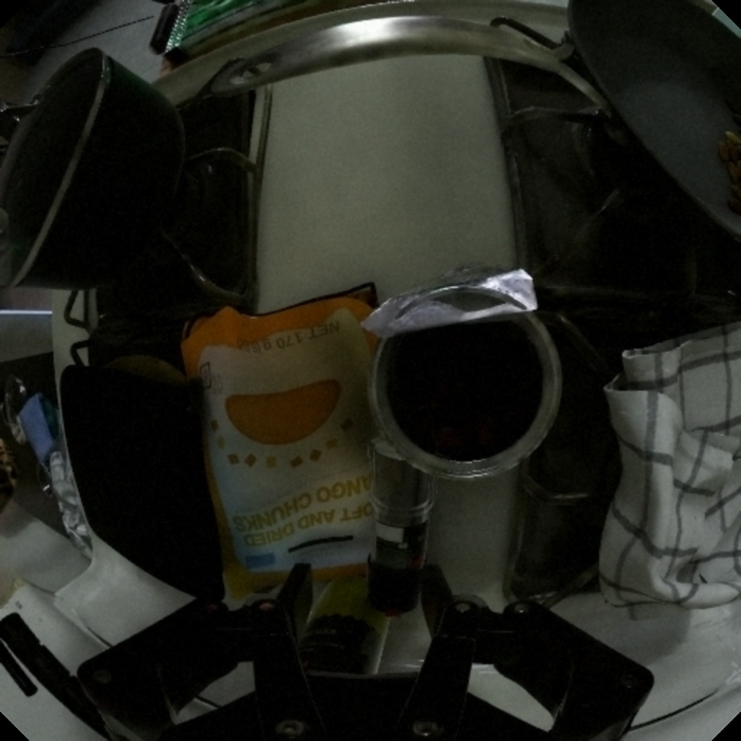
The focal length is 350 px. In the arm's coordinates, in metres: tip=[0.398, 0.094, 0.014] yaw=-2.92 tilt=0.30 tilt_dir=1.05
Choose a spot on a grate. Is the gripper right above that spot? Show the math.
Grate: at (654, 300)
Where the gripper would land: (384, 525)
Gap right in the image ≈ 0.172 m
Gap up in the image ≈ 0.136 m
Image right, in the arm's axes = (cos(yaw), sin(yaw)) = (cos(-2.92), sin(-2.92)) = (-0.976, -0.220)
Image up, in the arm's axes = (-sin(yaw), cos(yaw)) = (0.220, -0.976)
Move = gap right * image right + gap up * image up = 0.172 * (-0.976, -0.220) + 0.136 * (0.220, -0.976) = (-0.138, -0.171) m
New position = tip + move = (0.398, 0.094) + (-0.138, -0.171) = (0.260, -0.077) m
Length of the move = sqrt((-0.138)^2 + (-0.171)^2) = 0.220 m
Lined up (within 0.02 m)? 0.220 >= 0.02, so no
